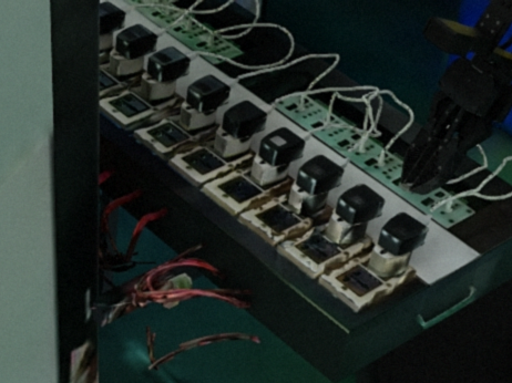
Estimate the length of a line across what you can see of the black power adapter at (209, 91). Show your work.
Physical span ~ 5.8 cm
Opposite edges: (186, 102), (226, 85)
Span in the image = sqrt((226 - 186)**2 + (102 - 85)**2) = 43 px
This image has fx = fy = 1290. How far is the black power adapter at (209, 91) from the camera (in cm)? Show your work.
Distance from the camera = focal length * physical span / span in the image = 1290 * 5.8 / 43 = 174.0 cm
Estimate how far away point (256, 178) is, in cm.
164.3
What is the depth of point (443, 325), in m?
2.228
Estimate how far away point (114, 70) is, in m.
1.789
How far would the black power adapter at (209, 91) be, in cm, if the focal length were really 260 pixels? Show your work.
Distance from the camera = focal length * physical span / span in the image = 260 * 5.8 / 43 = 35.1 cm
